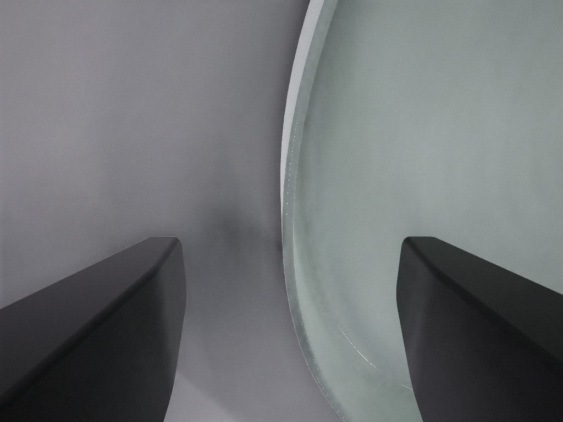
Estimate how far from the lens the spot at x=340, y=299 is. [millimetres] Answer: Around 125 millimetres.
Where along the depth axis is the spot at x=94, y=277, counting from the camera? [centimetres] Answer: Around 6.0 centimetres.
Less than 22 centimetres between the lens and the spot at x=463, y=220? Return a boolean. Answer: True
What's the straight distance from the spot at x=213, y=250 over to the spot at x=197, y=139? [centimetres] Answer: Around 2.2 centimetres.
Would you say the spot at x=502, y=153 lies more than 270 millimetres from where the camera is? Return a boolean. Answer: False
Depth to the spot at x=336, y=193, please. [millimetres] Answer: Around 111 millimetres.
